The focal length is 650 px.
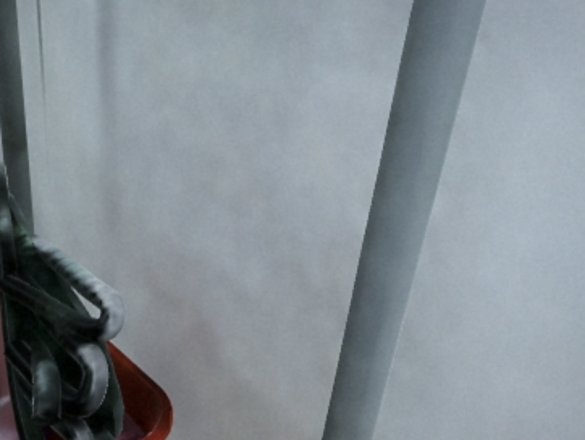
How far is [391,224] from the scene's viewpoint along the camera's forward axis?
268mm

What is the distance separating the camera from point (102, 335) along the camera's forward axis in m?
0.331

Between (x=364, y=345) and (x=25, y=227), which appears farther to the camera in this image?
(x=25, y=227)

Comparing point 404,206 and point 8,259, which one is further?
point 8,259

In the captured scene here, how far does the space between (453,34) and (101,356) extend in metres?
0.222

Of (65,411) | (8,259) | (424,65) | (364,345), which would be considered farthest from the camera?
(8,259)

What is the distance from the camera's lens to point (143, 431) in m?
0.494

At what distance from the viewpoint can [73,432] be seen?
32.1cm

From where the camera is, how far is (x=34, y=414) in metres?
0.301

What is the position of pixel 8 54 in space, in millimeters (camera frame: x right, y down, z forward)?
(-270, -157, 614)

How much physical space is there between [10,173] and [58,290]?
0.318 m

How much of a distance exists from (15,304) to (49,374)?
0.098m

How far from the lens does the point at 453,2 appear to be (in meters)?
0.233

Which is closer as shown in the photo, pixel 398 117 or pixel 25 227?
pixel 398 117

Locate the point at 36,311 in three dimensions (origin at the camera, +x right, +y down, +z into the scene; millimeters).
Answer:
(-153, 55, 375)

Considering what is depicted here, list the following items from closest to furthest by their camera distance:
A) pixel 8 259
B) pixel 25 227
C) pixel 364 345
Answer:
1. pixel 364 345
2. pixel 8 259
3. pixel 25 227

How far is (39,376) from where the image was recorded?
0.319 m

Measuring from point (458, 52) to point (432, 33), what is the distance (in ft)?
0.038

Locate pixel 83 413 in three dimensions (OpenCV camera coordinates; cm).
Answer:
(-10.5, 9.7, 31.4)

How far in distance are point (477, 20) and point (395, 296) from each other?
0.113 m

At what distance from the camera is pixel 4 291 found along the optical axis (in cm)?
40.2

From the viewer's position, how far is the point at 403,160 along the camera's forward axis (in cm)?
25.8

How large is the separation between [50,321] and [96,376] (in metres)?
0.062
